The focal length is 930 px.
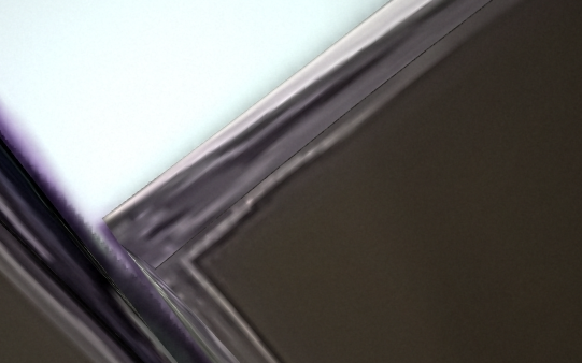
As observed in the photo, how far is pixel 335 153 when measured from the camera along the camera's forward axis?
165 millimetres

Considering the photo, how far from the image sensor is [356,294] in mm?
172

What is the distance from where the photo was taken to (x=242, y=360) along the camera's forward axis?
0.605 feet

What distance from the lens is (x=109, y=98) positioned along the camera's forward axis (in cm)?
17.9

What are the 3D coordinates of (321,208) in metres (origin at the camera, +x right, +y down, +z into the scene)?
(0.005, 0.005, 0.169)

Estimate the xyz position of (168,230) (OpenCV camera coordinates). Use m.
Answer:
(-0.024, 0.009, 0.180)

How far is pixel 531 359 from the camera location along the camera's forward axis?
169 mm

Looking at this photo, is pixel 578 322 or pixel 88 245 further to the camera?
pixel 88 245

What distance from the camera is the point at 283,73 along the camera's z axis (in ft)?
0.57

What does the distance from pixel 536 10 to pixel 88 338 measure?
0.11 meters

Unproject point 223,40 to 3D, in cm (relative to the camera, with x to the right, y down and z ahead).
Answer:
(-1.3, -2.6, 17.2)

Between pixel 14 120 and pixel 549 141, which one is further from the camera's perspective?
pixel 14 120

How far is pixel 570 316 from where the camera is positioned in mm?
166

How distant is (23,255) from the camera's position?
7.18 inches

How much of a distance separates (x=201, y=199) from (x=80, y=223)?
0.03 metres

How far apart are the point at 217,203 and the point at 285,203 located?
0.01 meters

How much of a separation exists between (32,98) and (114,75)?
1.8 centimetres

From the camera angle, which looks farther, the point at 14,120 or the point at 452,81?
the point at 14,120

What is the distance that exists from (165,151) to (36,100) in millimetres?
27

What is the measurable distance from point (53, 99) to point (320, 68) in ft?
0.17

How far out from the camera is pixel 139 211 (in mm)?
184
